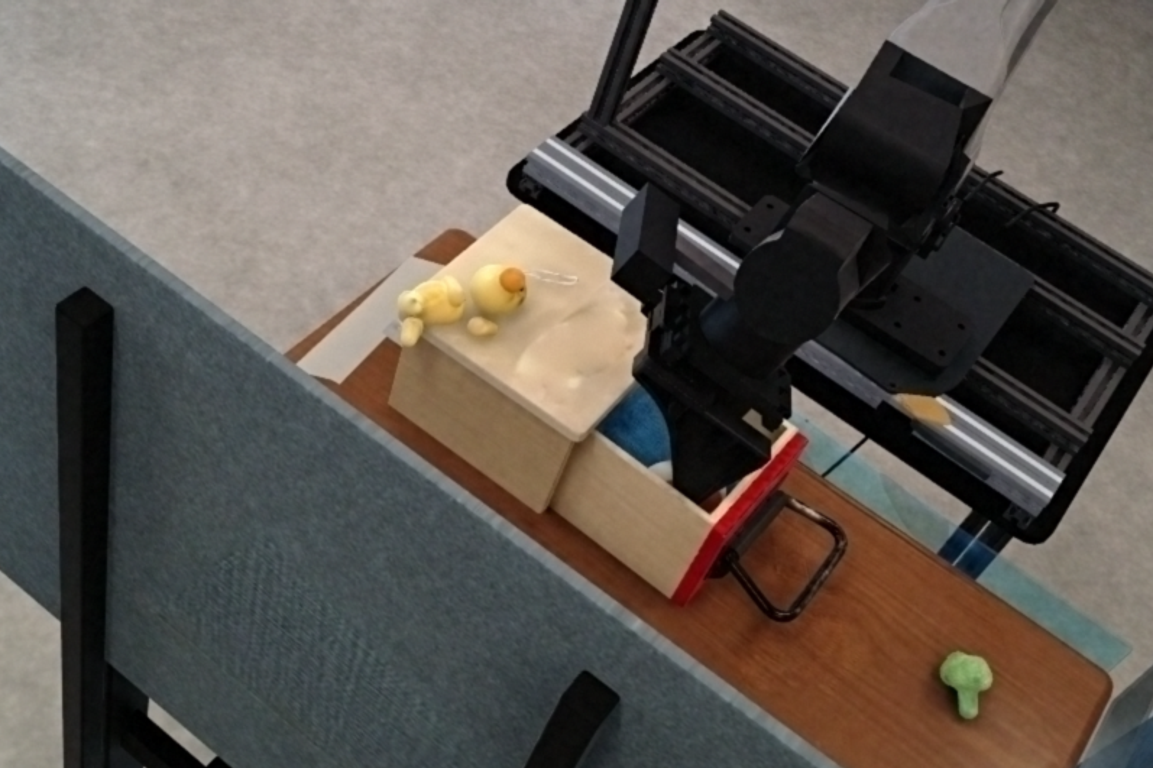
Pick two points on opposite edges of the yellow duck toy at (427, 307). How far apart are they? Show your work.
True size: about 4.2 cm
Edge pixels: (403, 321), (462, 289)
Size in pixels = sqrt((462 - 403)^2 + (321 - 289)^2) = 67 px
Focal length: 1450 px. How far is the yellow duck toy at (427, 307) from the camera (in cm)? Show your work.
Distance = focal length * true size / size in pixels = 1450 * 4.2 / 67 = 90.9 cm
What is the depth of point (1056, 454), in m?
1.147
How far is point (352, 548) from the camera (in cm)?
70.3
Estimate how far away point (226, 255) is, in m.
1.988
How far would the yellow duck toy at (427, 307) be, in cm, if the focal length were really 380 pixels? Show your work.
Distance = focal length * true size / size in pixels = 380 * 4.2 / 67 = 23.8 cm
